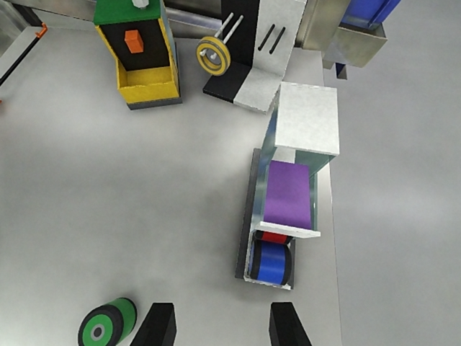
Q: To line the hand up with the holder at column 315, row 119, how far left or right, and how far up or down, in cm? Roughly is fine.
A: Right 7 centimetres, then up 11 centimetres.
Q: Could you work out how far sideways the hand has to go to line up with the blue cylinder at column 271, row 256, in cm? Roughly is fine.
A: Right 4 centimetres.
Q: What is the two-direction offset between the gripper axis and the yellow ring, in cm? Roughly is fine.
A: Left 2 centimetres, then up 19 centimetres.
